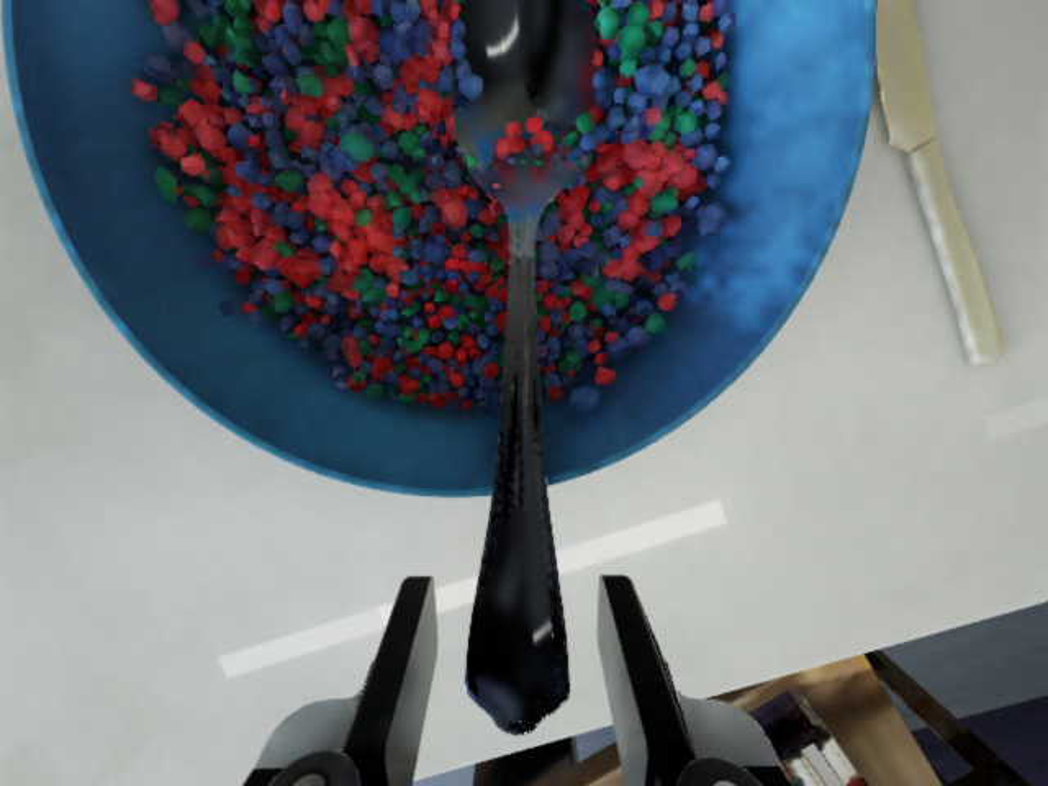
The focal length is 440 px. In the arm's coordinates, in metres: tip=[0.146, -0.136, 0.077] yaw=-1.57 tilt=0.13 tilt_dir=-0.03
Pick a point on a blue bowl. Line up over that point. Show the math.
Blue bowl: pixel (133, 256)
Where the gripper would land: (520, 484)
Error right in the picture ~ -0.092 m
Error up in the picture ~ 0.078 m
Picture right, in the arm's axes = (cos(yaw), sin(yaw)) = (cos(-1.57), sin(-1.57)) = (0.001, -1.000)
Picture up, in the arm's axes = (-sin(yaw), cos(yaw)) = (1.000, 0.001)
Move = error right * picture right + error up * picture up = -0.092 * (0.001, -1.000) + 0.078 * (1.000, 0.001) = (0.078, 0.092) m
Target = tip + move = (0.146, -0.136) + (0.078, 0.092) = (0.224, -0.044) m
Length of the move = sqrt(0.078**2 + 0.092**2) = 0.121 m
Lined up to begin with (within 0.02 m)? 0.121 >= 0.02, so no
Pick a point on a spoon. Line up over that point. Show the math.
Spoon: pixel (523, 36)
Where the gripper would land: (520, 484)
Error right in the picture ~ 0.000 m
Error up in the picture ~ 0.144 m
Picture right, in the arm's axes = (cos(yaw), sin(yaw)) = (cos(-1.57), sin(-1.57)) = (0.001, -1.000)
Picture up, in the arm's axes = (-sin(yaw), cos(yaw)) = (1.000, 0.001)
Move = error right * picture right + error up * picture up = 0.000 * (0.001, -1.000) + 0.144 * (1.000, 0.001) = (0.144, 0.000) m
Target = tip + move = (0.146, -0.136) + (0.144, 0.000) = (0.290, -0.136) m
Length of the move = sqrt(0.144**2 + 0.000**2) = 0.144 m
Lined up to begin with (within 0.02 m)? 0.144 >= 0.02, so no
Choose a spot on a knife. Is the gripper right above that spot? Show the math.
Knife: pixel (919, 128)
Where the gripper would land: (520, 484)
Error right in the picture ~ 0.134 m
Error up in the picture ~ 0.128 m
Picture right, in the arm's axes = (cos(yaw), sin(yaw)) = (cos(-1.57), sin(-1.57)) = (0.001, -1.000)
Picture up, in the arm's axes = (-sin(yaw), cos(yaw)) = (1.000, 0.001)
Move = error right * picture right + error up * picture up = 0.134 * (0.001, -1.000) + 0.128 * (1.000, 0.001) = (0.128, -0.134) m
Target = tip + move = (0.146, -0.136) + (0.128, -0.134) = (0.274, -0.270) m
Length of the move = sqrt(0.128**2 + (-0.134)**2) = 0.185 m
Lined up (within 0.02 m)? 0.185 >= 0.02, so no
